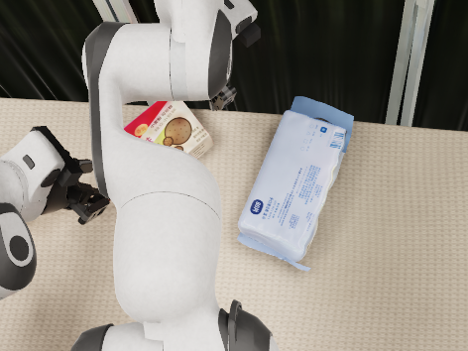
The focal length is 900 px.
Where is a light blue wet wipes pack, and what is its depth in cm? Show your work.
Pixel: (301, 198)
Edges: (271, 254), (322, 102)
Size in pixels = √((322 − 271)² + (254 − 102)²) = 160 px
Physical size ≈ 25.2 cm
Distance = focal length × physical size / size in pixels = 900 × 25.2 / 160 = 141.8 cm
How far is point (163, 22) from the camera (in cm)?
114.3
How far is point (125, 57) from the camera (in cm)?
107.3
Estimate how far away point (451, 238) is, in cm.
134.5
